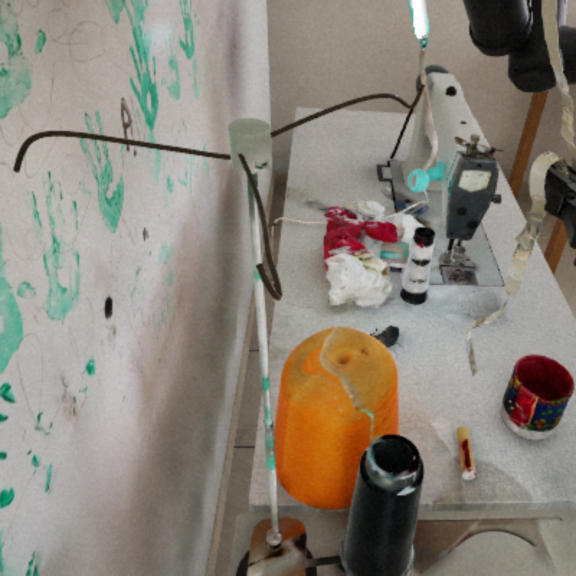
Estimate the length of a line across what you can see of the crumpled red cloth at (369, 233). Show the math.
Physical size ≈ 12.8 cm
Edges: (325, 233), (397, 233)
Size in the image = 397 - 325 = 72 px
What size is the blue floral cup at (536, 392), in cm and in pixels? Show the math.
Physical size ≈ 11.3 cm
Edges: (518, 434), (552, 360)
Size in the image = √((552 - 518)² + (434 - 360)²) = 81 px
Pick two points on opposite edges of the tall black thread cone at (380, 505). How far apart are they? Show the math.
Physical size ≈ 6.3 cm
Edges: (351, 501), (418, 512)
Size in the image = √((418 - 351)² + (512 - 501)²) = 68 px
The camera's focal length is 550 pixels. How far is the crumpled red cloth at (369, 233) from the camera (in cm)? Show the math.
Distance from the camera = focal length · physical size / size in the image = 550 · 12.8 / 72 = 97.8 cm
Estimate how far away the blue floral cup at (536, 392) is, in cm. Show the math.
Distance from the camera = focal length · physical size / size in the image = 550 · 11.3 / 81 = 76.7 cm
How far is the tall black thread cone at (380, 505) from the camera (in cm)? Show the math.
Distance from the camera = focal length · physical size / size in the image = 550 · 6.3 / 68 = 51.0 cm
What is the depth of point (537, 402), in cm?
70.3
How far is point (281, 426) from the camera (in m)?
0.60
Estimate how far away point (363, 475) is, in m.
0.47
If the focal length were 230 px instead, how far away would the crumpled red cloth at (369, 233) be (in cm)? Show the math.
Distance from the camera = focal length · physical size / size in the image = 230 · 12.8 / 72 = 40.9 cm
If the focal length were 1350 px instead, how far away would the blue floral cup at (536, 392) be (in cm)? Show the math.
Distance from the camera = focal length · physical size / size in the image = 1350 · 11.3 / 81 = 188.3 cm
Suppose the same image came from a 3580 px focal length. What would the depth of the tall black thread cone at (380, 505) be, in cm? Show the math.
Distance from the camera = focal length · physical size / size in the image = 3580 · 6.3 / 68 = 331.7 cm
